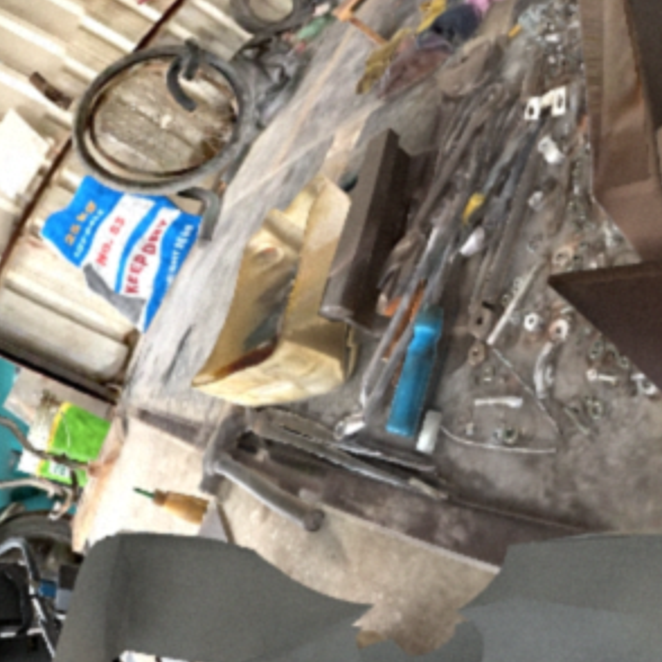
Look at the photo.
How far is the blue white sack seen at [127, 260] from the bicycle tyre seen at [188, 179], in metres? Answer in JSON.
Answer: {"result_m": 0.334}
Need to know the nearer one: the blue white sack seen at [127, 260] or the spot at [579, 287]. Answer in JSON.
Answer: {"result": "spot at [579, 287]"}
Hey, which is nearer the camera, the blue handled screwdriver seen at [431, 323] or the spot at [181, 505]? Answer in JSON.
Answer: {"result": "blue handled screwdriver seen at [431, 323]"}
